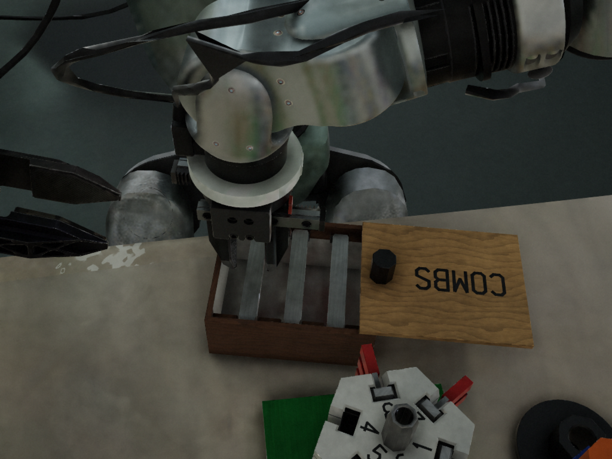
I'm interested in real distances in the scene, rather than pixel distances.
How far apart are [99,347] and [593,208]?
42.7cm

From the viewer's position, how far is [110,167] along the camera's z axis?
5.422ft

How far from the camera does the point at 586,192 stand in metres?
1.665

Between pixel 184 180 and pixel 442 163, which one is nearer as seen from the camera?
pixel 184 180

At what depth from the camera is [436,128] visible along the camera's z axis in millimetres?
1786

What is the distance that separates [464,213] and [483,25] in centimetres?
30.7

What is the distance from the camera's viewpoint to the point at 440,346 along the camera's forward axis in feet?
1.657

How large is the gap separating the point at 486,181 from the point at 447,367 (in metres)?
1.248

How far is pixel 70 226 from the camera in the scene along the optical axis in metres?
0.373

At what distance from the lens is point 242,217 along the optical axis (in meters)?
0.396

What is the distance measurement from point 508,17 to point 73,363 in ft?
1.206

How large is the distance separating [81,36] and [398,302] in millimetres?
1763

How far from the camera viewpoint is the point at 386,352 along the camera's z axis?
1.639 ft

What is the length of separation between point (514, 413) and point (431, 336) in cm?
8.8

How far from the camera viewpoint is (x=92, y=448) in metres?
0.447

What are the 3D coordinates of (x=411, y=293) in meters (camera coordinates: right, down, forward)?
(0.073, 0.045, 0.472)

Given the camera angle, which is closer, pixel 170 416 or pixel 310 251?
pixel 170 416

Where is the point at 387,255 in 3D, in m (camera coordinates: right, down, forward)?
(0.056, 0.018, 0.467)

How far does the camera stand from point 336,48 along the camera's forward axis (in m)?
0.300

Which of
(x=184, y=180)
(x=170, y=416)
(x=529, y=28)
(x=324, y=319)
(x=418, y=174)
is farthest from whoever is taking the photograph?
(x=418, y=174)

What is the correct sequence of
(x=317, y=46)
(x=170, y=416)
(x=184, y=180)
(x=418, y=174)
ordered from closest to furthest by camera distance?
(x=317, y=46) < (x=184, y=180) < (x=170, y=416) < (x=418, y=174)

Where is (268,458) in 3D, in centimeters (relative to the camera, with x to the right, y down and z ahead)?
(-2.4, 14.6, 43.3)
